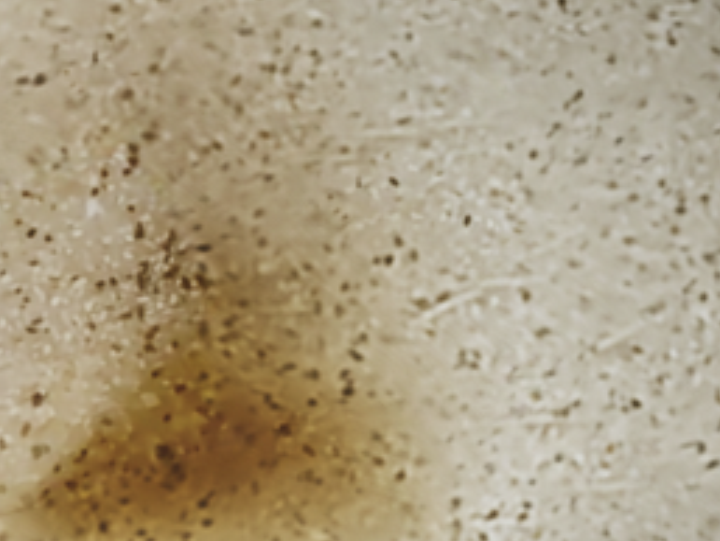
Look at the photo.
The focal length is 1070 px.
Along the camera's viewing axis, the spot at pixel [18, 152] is 100.4 cm out.
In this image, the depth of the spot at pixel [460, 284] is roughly 95.4 cm.
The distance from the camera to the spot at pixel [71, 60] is 102.5 cm.
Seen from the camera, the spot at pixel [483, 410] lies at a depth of 92.4 cm.
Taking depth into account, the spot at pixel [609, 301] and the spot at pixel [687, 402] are 11.2 cm apart.
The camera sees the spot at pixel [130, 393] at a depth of 94.2 cm.
